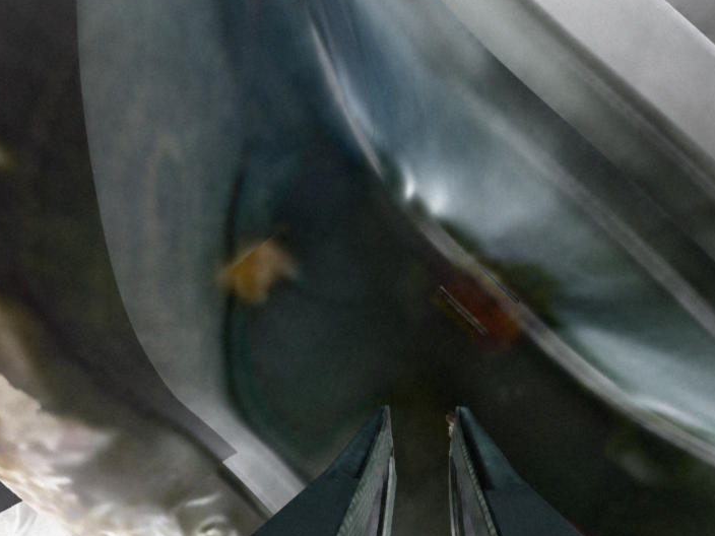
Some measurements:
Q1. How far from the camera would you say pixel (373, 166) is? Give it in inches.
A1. 4.7 inches from the camera.

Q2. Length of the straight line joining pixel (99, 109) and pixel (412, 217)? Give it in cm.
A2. 8.9 centimetres or so.

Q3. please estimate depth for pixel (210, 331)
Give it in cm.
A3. About 12.2 centimetres.

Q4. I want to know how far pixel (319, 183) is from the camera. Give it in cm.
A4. 12.2 centimetres.

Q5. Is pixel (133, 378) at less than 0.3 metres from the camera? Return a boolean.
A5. True

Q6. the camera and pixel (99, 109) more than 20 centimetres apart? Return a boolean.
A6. False

